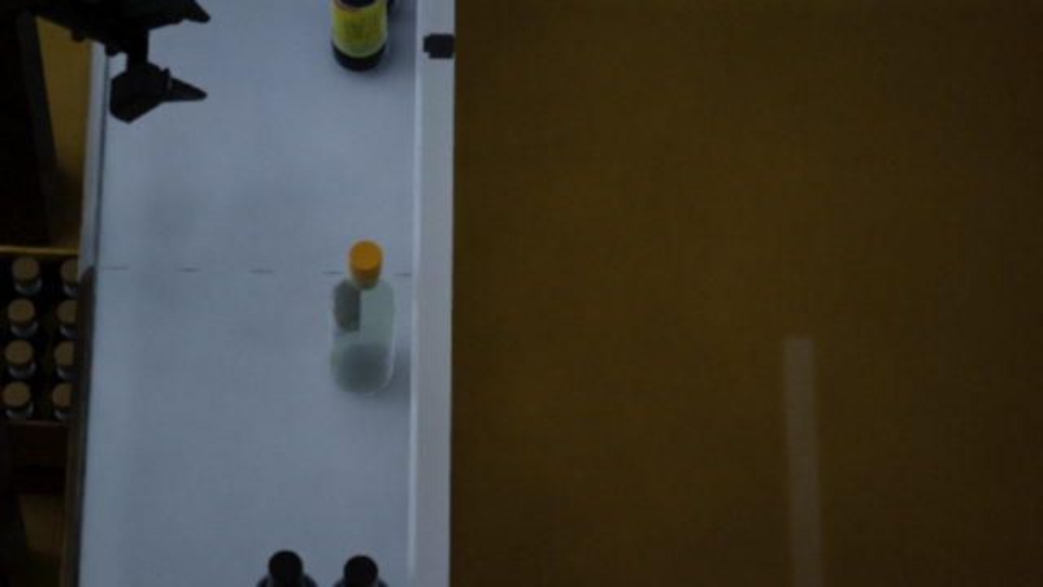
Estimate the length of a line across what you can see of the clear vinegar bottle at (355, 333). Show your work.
Physical size ≈ 6.7 cm
Edges: (329, 333), (393, 333)
Size in pixels = 393 - 329 = 64 px
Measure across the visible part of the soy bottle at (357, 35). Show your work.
Physical size ≈ 6.2 cm
Edges: (331, 35), (387, 35)
Size in pixels = 387 - 331 = 56 px
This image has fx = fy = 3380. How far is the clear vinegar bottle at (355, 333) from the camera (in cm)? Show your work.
Distance from the camera = focal length * physical size / size in pixels = 3380 * 6.7 / 64 = 353.8 cm
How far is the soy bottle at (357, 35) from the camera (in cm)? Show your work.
Distance from the camera = focal length * physical size / size in pixels = 3380 * 6.2 / 56 = 374.2 cm
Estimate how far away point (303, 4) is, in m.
3.783
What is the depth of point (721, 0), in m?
5.185
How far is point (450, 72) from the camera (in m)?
3.207
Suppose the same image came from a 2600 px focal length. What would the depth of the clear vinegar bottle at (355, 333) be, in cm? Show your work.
Distance from the camera = focal length * physical size / size in pixels = 2600 * 6.7 / 64 = 272.2 cm
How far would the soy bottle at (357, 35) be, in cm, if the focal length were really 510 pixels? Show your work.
Distance from the camera = focal length * physical size / size in pixels = 510 * 6.2 / 56 = 56.5 cm
